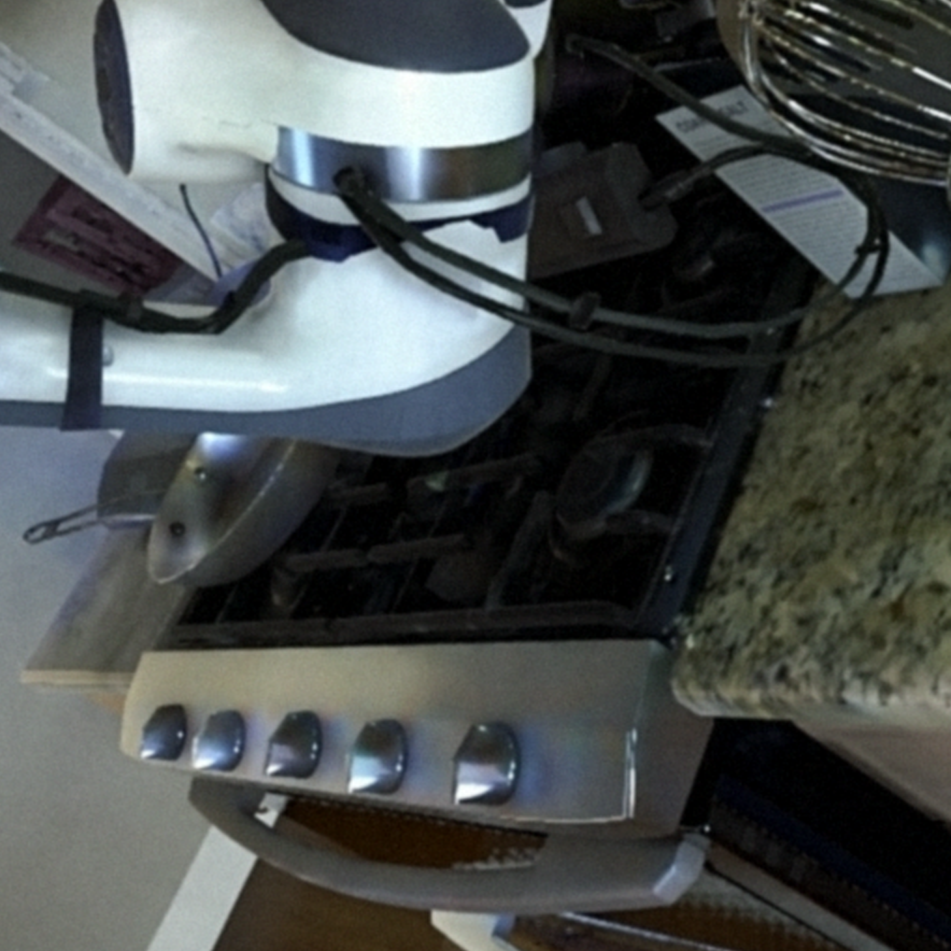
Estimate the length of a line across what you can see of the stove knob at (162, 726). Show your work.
True span ≈ 4.4 cm
Opposite edges: (162, 706), (162, 760)
Span in pixels = 760 − 706 = 54 px
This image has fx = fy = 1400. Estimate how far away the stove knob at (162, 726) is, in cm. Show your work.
Distance from the camera = focal length × true span / span in pixels = 1400 × 4.4 / 54 = 114.1 cm
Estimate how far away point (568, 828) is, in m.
0.75
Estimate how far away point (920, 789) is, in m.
0.74
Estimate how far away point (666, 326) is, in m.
0.47
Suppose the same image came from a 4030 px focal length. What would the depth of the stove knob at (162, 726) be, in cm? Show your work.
Distance from the camera = focal length × true span / span in pixels = 4030 × 4.4 / 54 = 328.4 cm
